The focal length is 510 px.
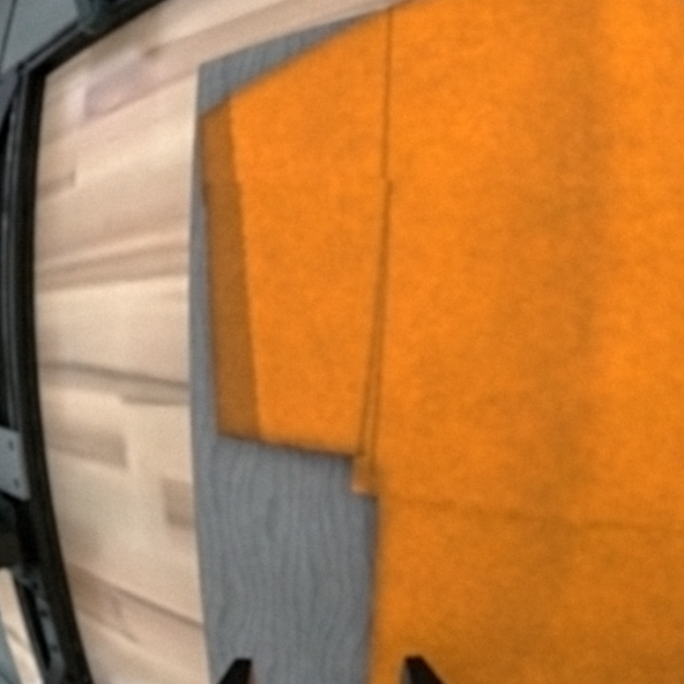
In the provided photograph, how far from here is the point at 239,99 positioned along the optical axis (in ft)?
0.447

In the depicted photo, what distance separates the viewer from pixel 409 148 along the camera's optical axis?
11.5 centimetres

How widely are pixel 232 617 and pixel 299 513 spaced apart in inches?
2.12

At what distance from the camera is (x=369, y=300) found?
12.2 centimetres

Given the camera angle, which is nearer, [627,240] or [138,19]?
[627,240]

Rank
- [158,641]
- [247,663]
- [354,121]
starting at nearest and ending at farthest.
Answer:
[247,663]
[354,121]
[158,641]

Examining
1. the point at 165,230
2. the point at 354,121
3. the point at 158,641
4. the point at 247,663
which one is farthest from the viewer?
the point at 158,641

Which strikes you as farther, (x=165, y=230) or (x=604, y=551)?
(x=165, y=230)

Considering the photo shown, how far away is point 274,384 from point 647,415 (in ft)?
0.303

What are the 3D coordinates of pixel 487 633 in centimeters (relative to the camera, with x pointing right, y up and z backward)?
(3.7, -7.3, -11.1)

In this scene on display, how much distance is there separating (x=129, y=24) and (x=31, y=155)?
0.126 meters

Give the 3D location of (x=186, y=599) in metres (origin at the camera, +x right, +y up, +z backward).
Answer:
(-0.091, -0.156, -0.272)

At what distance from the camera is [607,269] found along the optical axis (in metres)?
0.097

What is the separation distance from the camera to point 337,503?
0.134 meters

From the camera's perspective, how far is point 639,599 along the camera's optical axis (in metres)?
0.094

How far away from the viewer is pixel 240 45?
0.233 meters

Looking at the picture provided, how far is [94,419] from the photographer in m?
0.300

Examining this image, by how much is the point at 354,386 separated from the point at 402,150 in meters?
0.058

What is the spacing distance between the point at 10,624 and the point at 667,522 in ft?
1.954

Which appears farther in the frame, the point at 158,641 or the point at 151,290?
the point at 158,641

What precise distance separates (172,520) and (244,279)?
0.633 feet

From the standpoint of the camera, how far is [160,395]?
0.269m

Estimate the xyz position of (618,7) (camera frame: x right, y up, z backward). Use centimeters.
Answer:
(6.5, 7.5, -8.8)
